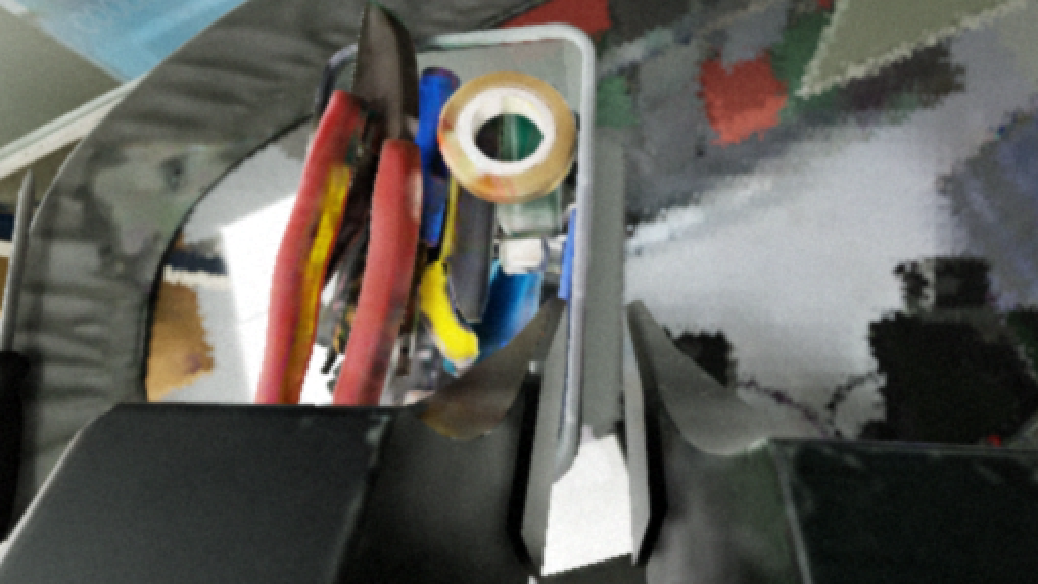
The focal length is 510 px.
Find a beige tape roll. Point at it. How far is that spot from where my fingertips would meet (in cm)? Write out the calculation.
Where the fingertips would meet: at (594, 296), depth ~ 14.2 cm
Beige tape roll: at (468, 160), depth ~ 18.3 cm
Forward = object depth - fingertip depth = 18.3 - 14.2 = 4.1 cm
Right of the fingertips ~ -4.4 cm
Down from the fingertips ~ -4.6 cm
Total distance = sqrt(forward**2 + right**2 + down**2) = sqrt(4.1**2 + (-4.4)**2 + (-4.6)**2) = 7.6 cm
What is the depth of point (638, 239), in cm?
22.0
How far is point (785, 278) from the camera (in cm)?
20.6
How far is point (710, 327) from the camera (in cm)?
20.8
